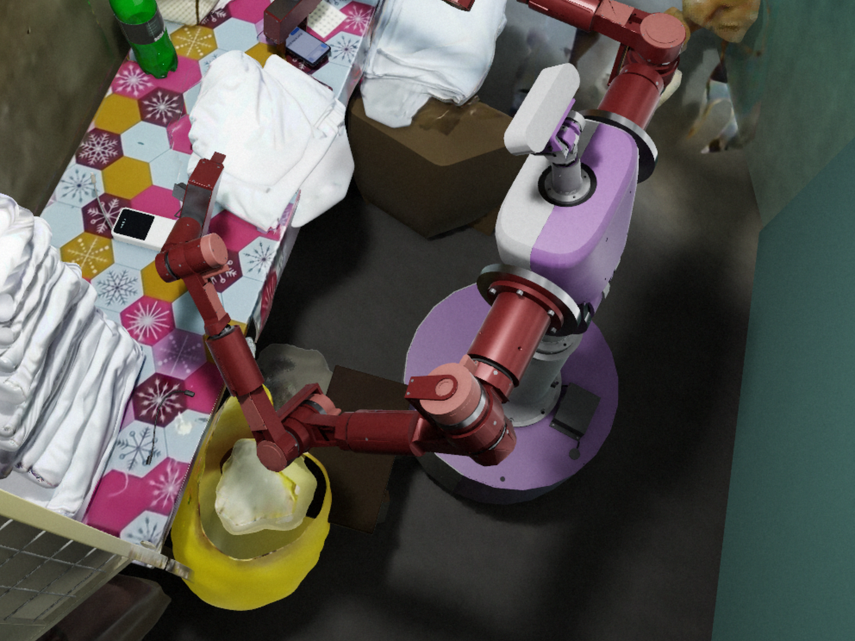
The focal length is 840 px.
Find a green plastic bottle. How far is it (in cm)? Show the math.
Location: (153, 36)
Edge pixels: (124, 34), (162, 17)
Size in the image = sqrt((162 - 124)^2 + (34 - 17)^2) = 42 px
Actual size: about 8.8 cm
Depth = focal length * actual size / size in the image = 840 * 8.8 / 42 = 176.0 cm
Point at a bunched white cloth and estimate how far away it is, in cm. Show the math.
Location: (232, 98)
Edge pixels: (199, 90), (303, 155)
Size in the image = sqrt((303 - 199)^2 + (155 - 90)^2) = 123 px
Actual size: about 26.3 cm
Depth = focal length * actual size / size in the image = 840 * 26.3 / 123 = 179.6 cm
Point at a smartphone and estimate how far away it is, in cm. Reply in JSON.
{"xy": [308, 42], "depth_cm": 195.4}
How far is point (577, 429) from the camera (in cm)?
208.5
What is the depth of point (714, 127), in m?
2.929
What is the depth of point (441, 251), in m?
2.631
